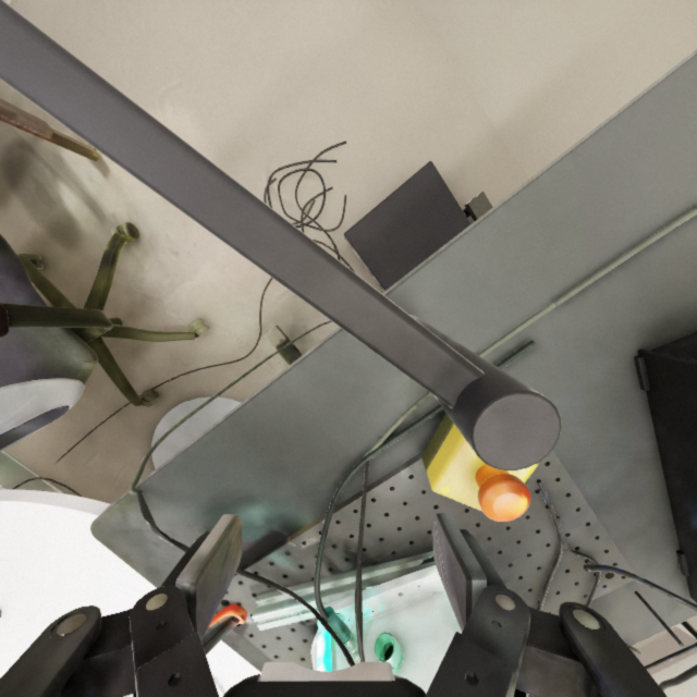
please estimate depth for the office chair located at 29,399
~0.572 m.

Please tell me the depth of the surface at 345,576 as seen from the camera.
~0.345 m.

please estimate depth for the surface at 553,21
~0.897 m.

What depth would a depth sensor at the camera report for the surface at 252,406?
~0.301 m.

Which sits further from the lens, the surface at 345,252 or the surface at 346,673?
The surface at 345,252.

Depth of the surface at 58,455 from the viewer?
~1.280 m.

